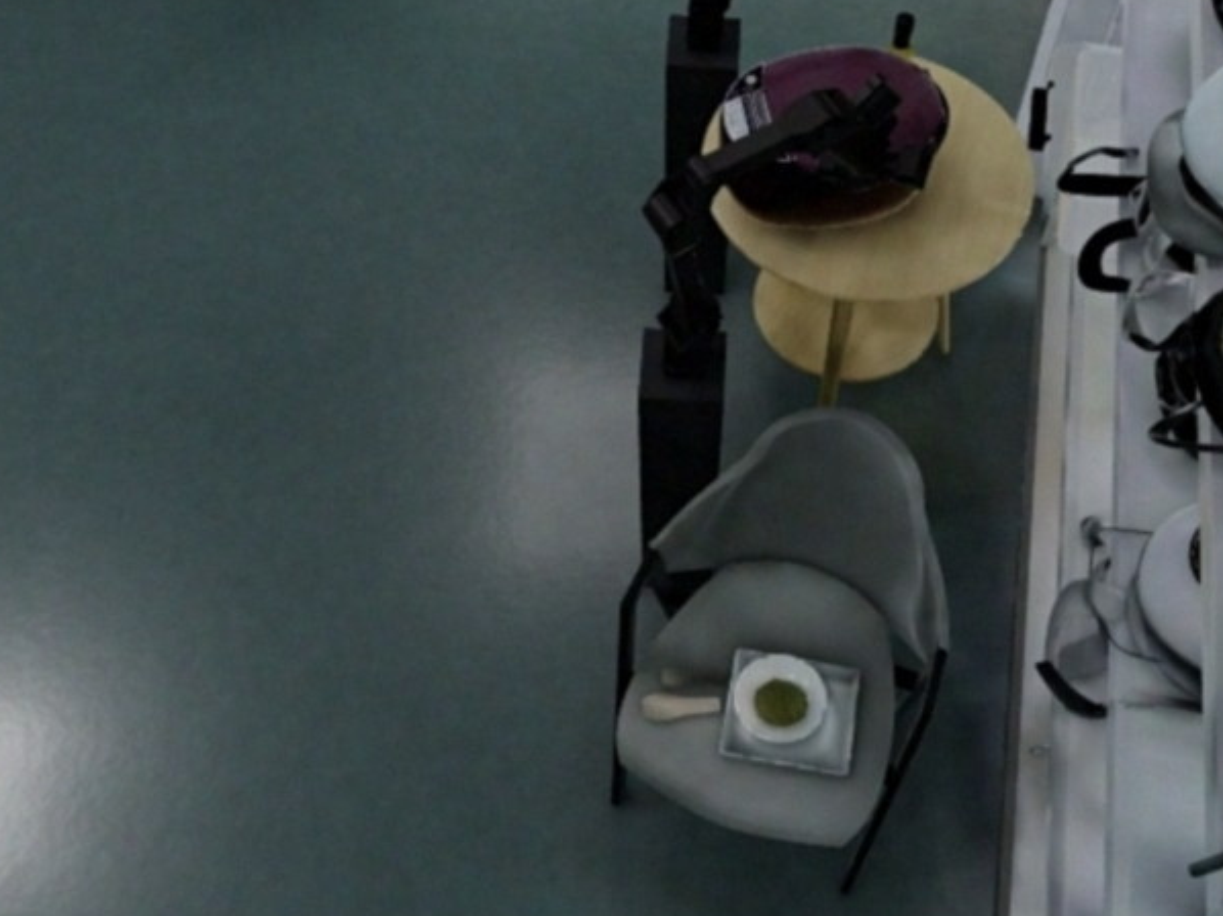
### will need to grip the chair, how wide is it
1.7ft.

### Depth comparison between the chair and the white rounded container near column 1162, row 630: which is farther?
The chair.

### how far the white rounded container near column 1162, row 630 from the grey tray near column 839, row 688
1.9ft.

